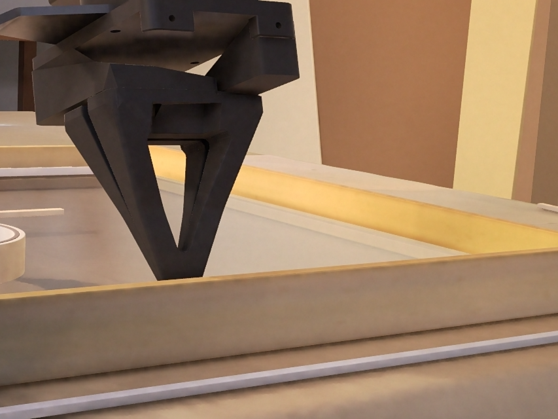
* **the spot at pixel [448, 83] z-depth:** 6.2 feet
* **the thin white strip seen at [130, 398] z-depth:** 1.3 feet
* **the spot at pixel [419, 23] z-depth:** 6.4 feet
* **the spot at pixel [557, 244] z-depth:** 2.0 feet
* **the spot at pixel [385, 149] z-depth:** 6.5 feet
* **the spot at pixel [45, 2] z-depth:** 7.7 feet
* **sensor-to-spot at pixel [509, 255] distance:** 1.8 feet
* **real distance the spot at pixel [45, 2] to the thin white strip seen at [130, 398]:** 6.7 feet
